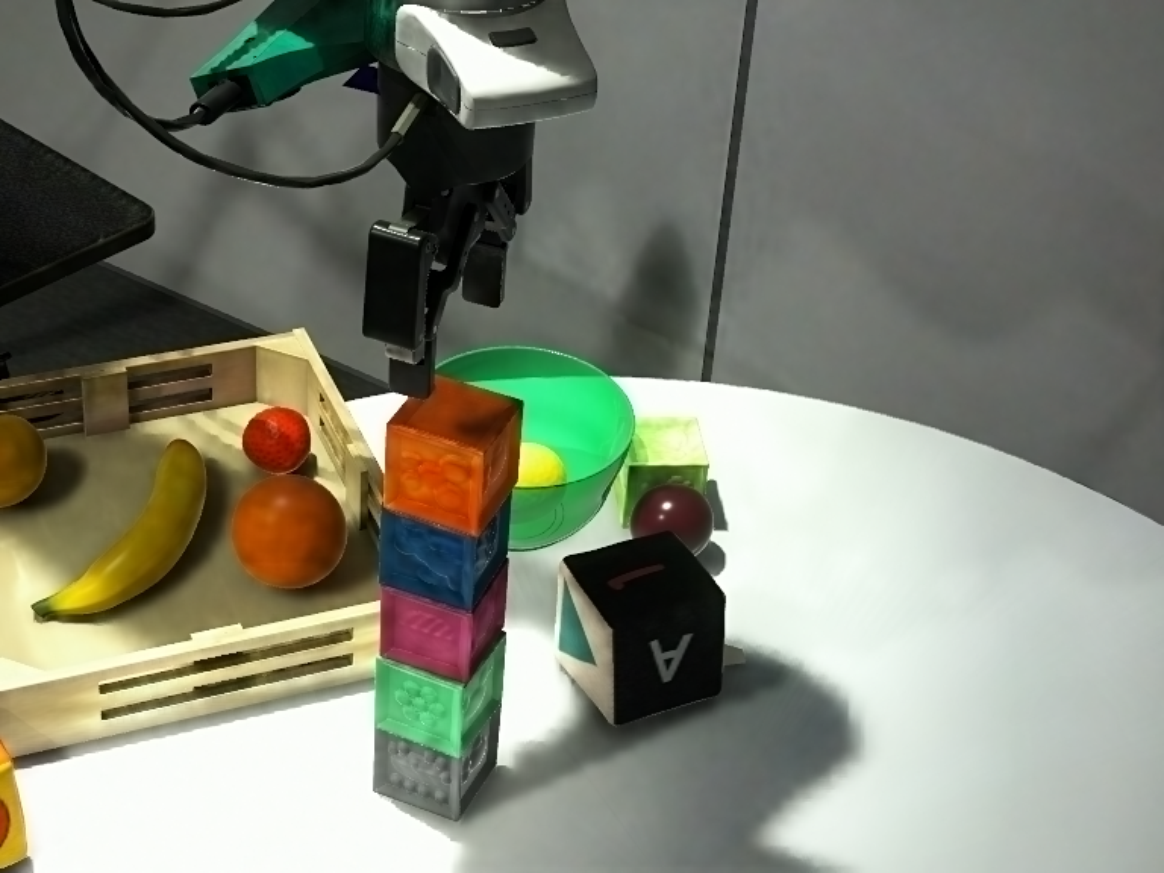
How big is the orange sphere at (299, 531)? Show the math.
Real size ≈ 7.1 cm
Edges: (232, 531), (347, 531)
Size in pixels = 347 - 232 = 115 px
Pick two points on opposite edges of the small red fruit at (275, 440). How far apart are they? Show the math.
Real size ≈ 4.5 cm
Edges: (242, 440), (310, 440)
Size in pixels = 310 - 242 = 68 px
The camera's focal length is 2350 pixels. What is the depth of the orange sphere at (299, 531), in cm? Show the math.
Depth = focal length * real size / size in pixels = 2350 * 7.1 / 115 = 145.1 cm
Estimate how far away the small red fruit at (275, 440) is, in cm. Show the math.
Depth = focal length * real size / size in pixels = 2350 * 4.5 / 68 = 155.5 cm
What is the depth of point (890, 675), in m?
1.468
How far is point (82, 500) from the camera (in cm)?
154.2
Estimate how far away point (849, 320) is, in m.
2.498
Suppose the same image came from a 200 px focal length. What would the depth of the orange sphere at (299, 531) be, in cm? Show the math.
Depth = focal length * real size / size in pixels = 200 * 7.1 / 115 = 12.3 cm
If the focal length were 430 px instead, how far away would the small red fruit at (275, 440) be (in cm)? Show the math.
Depth = focal length * real size / size in pixels = 430 * 4.5 / 68 = 28.5 cm
